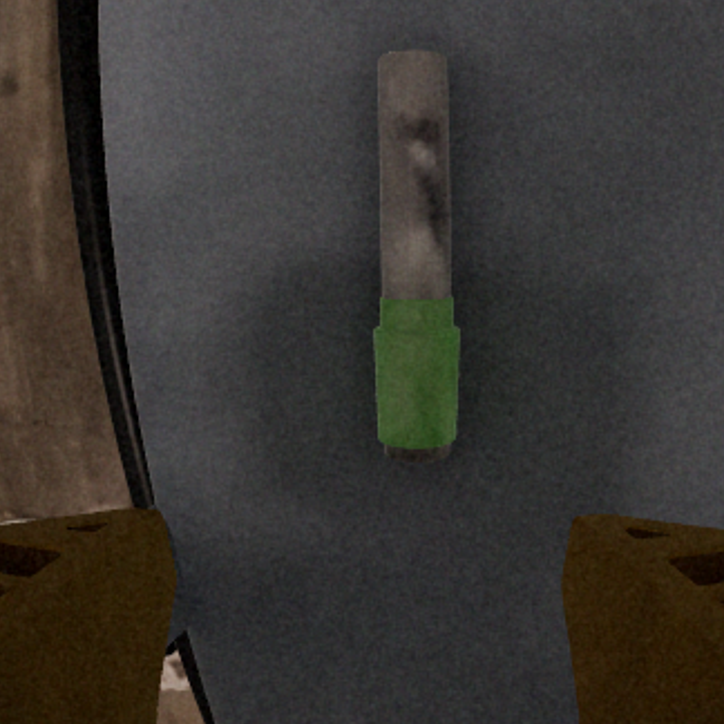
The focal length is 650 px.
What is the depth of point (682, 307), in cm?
15.1
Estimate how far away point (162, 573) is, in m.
0.08
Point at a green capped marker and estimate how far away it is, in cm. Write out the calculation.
Location: (401, 119)
Opposite edges: (412, 49), (416, 299)
Size in pixels = sqrt((416 - 412)^2 + (299 - 49)^2) = 250 px
Real size ≈ 5.8 cm
Depth = focal length * real size / size in pixels = 650 * 5.8 / 250 = 15.1 cm
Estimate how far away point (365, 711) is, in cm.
17.0
